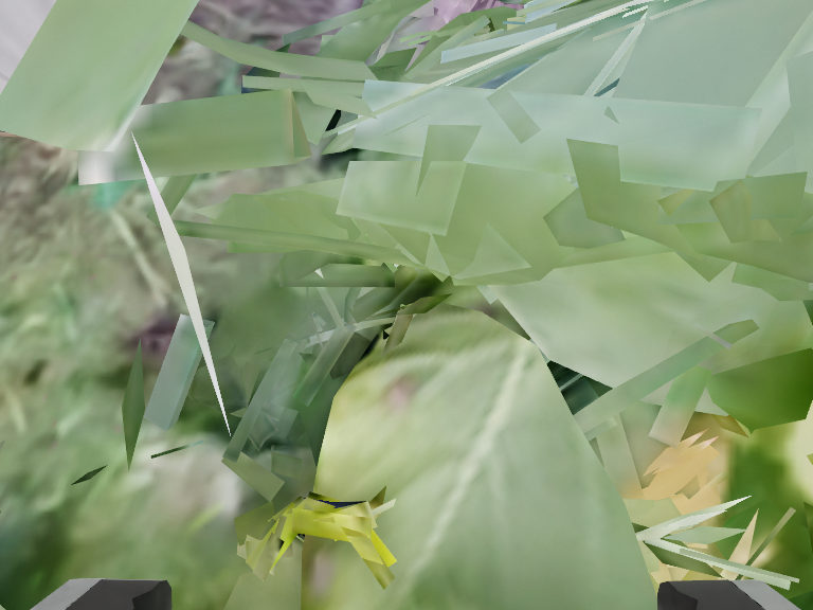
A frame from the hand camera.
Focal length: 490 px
**Question:** State the lateral offset of pixel (467, 369) with respect to the gripper tips. [cm]
**Answer:** 1.9 to the right

**Question:** Starting from the current fingertip position, how should the arm move in the gripper frame to reach pixel (367, 438) (cm)?
**Answer:** 1.7 to the left, 0.4 up, 10.3 forward

**Question:** How far do the fingertips need to slide left or right to match up with pixel (612, 609) (cm)?
**Answer:** 4.5 to the right

**Question:** How far past the fingertips, in the pointing direction, is pixel (612, 609) (cm)?
**Answer:** 3.1

